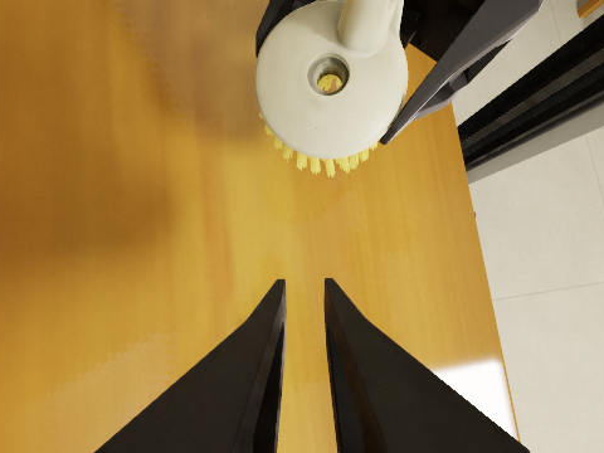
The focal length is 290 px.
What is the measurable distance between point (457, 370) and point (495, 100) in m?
0.479

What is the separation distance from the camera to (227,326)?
213 millimetres

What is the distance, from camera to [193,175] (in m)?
0.226

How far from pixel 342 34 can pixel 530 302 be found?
4.163 ft

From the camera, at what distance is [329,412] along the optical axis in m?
0.211

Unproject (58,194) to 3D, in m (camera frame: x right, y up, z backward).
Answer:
(-0.175, 0.023, -0.215)

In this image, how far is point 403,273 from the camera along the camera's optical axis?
232 mm

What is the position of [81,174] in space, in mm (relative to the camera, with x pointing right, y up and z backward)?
(-161, 38, -218)

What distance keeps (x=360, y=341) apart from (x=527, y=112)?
1.842ft

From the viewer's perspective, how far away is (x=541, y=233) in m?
1.078

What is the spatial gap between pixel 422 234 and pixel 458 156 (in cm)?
7.8

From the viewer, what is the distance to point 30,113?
22.1 centimetres

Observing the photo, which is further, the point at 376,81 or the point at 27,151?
the point at 27,151

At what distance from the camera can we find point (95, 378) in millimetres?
200

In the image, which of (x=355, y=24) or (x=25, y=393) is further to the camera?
(x=25, y=393)

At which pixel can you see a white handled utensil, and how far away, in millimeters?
[310,34], 119 millimeters

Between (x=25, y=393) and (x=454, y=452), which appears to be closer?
(x=454, y=452)

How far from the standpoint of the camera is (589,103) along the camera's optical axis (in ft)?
1.217
